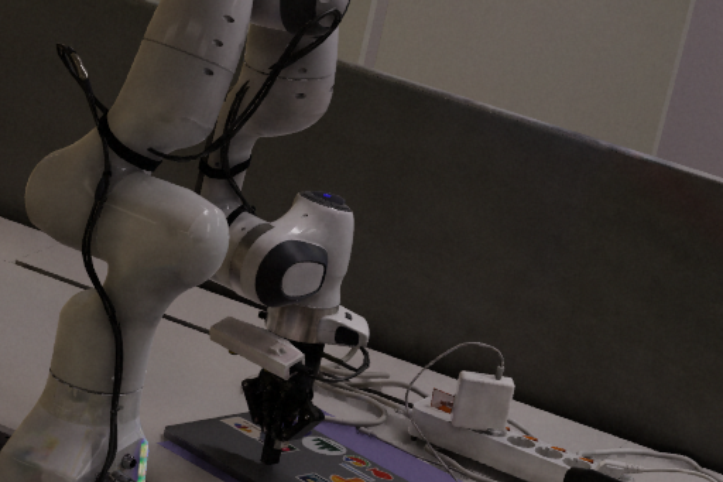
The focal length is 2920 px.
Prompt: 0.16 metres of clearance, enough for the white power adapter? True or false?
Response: true

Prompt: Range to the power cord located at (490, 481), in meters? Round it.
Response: approx. 3.9 metres

